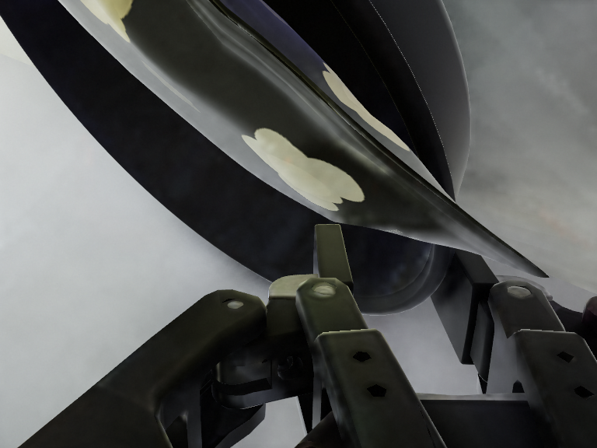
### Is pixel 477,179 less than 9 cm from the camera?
No

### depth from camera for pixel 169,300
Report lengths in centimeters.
25.9 cm

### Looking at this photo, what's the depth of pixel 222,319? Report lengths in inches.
4.6 in

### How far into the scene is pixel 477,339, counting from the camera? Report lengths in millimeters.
137 mm

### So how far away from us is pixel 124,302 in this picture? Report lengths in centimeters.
26.5 cm

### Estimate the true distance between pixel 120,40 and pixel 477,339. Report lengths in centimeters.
9.8 cm

